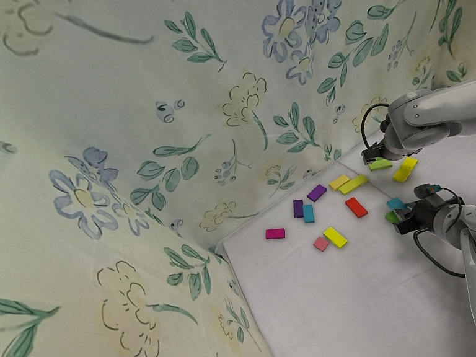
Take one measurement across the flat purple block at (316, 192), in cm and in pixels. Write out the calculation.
True size ≈ 6.4 cm
Edges: (310, 199), (323, 186)
Size in pixels = √((323 - 310)² + (199 - 186)²) = 18 px
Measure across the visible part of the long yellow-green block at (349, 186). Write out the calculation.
True size ≈ 9.2 cm
Edges: (340, 192), (365, 177)
Size in pixels = √((365 - 340)² + (192 - 177)²) = 29 px
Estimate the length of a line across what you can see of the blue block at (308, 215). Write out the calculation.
True size ≈ 6.3 cm
Edges: (307, 204), (309, 223)
Size in pixels = √((309 - 307)² + (223 - 204)²) = 19 px
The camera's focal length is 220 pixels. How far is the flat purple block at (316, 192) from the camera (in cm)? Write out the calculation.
Distance from the camera = focal length × true size / size in pixels = 220 × 6.4 / 18 = 78.2 cm
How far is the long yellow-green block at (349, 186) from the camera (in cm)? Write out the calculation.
Distance from the camera = focal length × true size / size in pixels = 220 × 9.2 / 29 = 69.8 cm
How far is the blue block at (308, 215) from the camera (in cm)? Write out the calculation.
Distance from the camera = focal length × true size / size in pixels = 220 × 6.3 / 19 = 72.9 cm
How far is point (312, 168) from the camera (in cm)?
77.1
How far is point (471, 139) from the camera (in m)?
0.668
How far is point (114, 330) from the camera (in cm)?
25.2
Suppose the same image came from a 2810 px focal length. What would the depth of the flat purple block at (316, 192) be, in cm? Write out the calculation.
Distance from the camera = focal length × true size / size in pixels = 2810 × 6.4 / 18 = 999.1 cm
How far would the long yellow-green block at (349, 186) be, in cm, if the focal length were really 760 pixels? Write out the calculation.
Distance from the camera = focal length × true size / size in pixels = 760 × 9.2 / 29 = 241.1 cm
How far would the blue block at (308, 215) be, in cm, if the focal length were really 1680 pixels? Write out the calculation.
Distance from the camera = focal length × true size / size in pixels = 1680 × 6.3 / 19 = 557.1 cm
